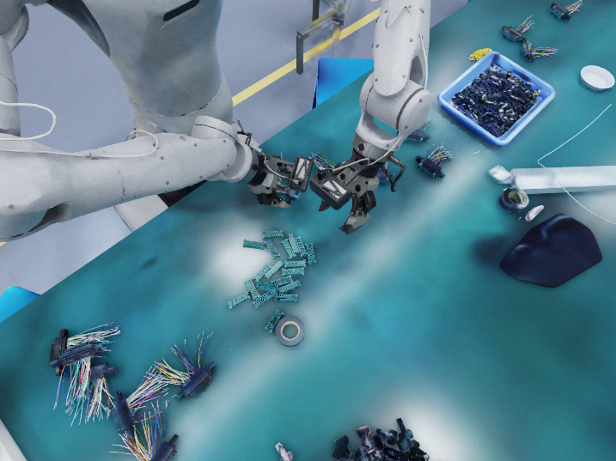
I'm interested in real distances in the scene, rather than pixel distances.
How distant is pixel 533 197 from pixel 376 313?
1.791ft

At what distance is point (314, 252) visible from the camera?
881 mm

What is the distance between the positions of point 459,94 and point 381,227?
517 millimetres

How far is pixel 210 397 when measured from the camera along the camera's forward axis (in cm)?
73.3

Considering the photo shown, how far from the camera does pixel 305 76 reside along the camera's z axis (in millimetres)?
2173

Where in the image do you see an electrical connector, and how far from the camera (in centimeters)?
(204, 376), 72.7 centimeters

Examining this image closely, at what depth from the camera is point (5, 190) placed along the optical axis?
384 mm

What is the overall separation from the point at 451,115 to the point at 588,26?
0.73 m

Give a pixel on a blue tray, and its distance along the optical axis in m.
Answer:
(492, 57), 1.172 m

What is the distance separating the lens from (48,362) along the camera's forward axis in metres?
0.76

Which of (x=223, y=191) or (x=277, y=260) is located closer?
(x=277, y=260)

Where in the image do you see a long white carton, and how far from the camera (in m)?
(582, 179), 0.961 m

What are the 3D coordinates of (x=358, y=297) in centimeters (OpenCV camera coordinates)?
(11.7, 15.4, 83.3)

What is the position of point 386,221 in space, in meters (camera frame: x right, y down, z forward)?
(0.199, -0.022, 0.924)

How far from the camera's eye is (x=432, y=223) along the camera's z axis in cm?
92.5

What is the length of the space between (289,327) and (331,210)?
1.031 ft

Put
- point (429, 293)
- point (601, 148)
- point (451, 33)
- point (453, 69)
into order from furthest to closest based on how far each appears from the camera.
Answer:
1. point (451, 33)
2. point (453, 69)
3. point (601, 148)
4. point (429, 293)

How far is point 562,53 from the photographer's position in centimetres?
123.2

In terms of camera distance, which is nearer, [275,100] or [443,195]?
[443,195]

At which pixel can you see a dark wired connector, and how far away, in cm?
(75, 358), 71.9 cm

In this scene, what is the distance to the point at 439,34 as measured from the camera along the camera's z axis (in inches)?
49.63
